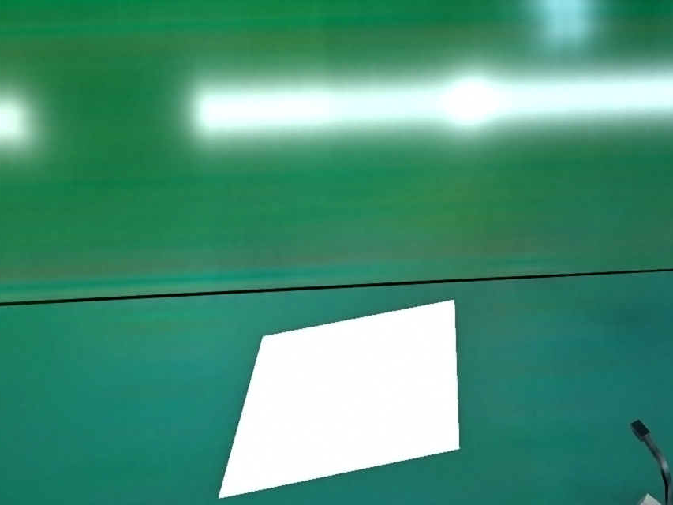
Input: What is the depth value of the small white card located at (374, 418)?
(A) 26.1 cm
(B) 40.2 cm
(C) 16.9 cm
Output: (C)
Input: In this picture, how far from the camera is point (345, 272)?
(A) 6.3 cm
(B) 17.8 cm
(C) 10.6 cm
Output: (B)
Input: If I'm looking through this camera, how far away is point (405, 232)?
(A) 39.1 cm
(B) 18.2 cm
(C) 57.4 cm
(D) 26.7 cm
Output: (B)
Input: Between the small white card located at (374, 418) and point (297, 3), what's the distance?
(A) 39.5 cm
(B) 20.2 cm
(C) 10.3 cm
(D) 77.4 cm
Output: (C)
Input: Point (297, 3) — depth?
(A) 19.4 cm
(B) 13.8 cm
Output: (A)
Input: What distance is point (1, 34) from the camera at?
(A) 32.0 cm
(B) 18.7 cm
Output: (B)
